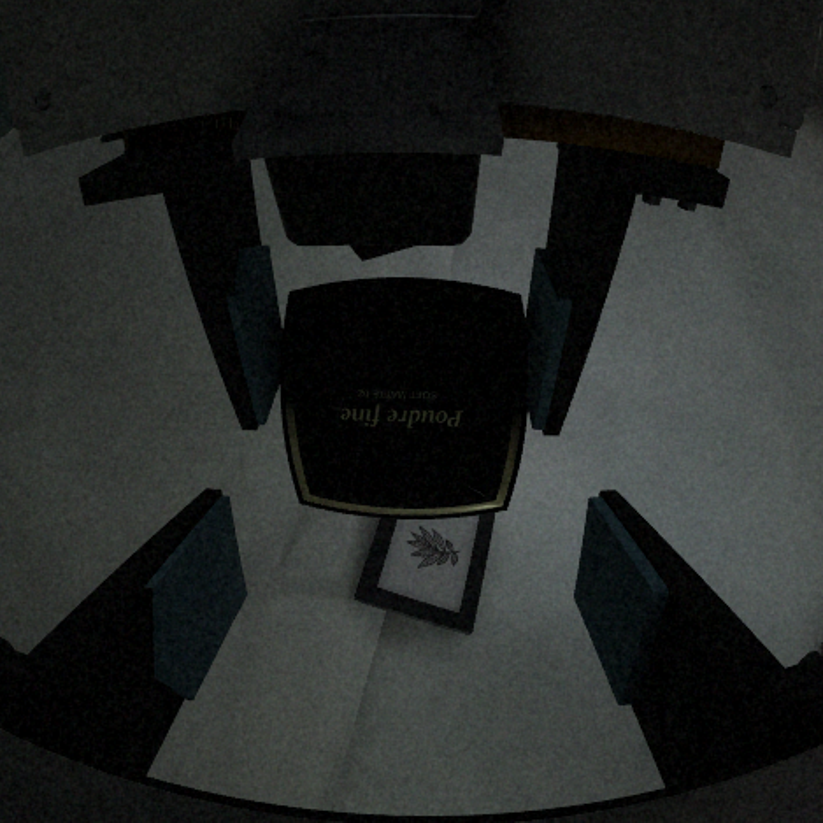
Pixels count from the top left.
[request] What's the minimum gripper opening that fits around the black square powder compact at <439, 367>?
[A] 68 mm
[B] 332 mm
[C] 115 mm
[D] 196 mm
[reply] [A]
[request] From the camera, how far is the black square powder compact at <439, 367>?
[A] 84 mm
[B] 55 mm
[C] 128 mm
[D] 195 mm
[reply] [C]
